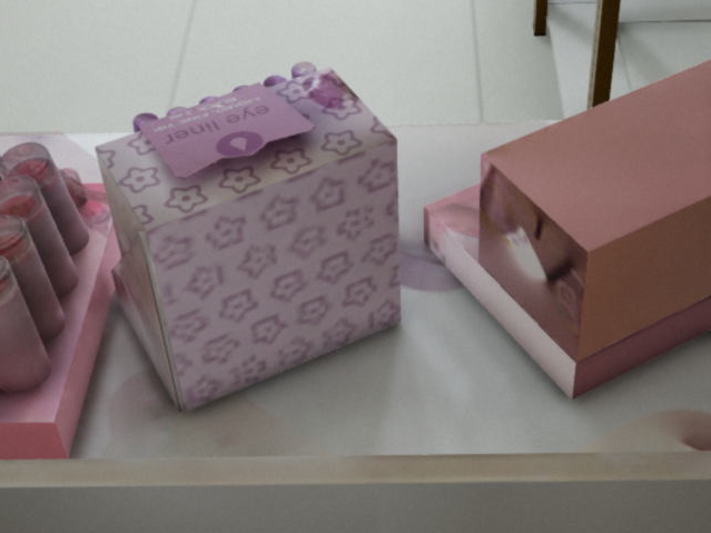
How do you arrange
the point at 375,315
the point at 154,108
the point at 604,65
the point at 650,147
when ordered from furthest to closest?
the point at 154,108 > the point at 604,65 > the point at 375,315 > the point at 650,147

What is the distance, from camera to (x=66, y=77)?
264.7 centimetres

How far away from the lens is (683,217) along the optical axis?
1.844 ft

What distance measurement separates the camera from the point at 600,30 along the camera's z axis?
1.697 metres

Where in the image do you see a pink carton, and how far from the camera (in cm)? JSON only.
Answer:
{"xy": [536, 247], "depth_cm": 58.0}

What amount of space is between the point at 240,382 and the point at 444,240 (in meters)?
0.140

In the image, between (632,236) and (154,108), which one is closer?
(632,236)

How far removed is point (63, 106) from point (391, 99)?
693 millimetres

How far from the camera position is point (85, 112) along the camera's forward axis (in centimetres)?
254.6

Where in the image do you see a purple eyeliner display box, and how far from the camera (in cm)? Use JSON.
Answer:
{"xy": [306, 166], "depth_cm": 55.5}

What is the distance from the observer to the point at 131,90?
2.596 meters

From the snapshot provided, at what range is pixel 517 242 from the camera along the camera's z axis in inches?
23.45

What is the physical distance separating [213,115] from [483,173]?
0.136 meters

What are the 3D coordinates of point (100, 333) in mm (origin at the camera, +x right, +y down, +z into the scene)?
(-138, 36, 655)

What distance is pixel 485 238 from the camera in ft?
2.054

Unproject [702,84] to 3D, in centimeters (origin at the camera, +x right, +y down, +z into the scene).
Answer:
(18.0, -9.4, 62.7)

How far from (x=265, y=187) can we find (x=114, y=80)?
2168 mm

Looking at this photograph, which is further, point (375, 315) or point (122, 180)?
point (375, 315)

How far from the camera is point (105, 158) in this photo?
567 mm
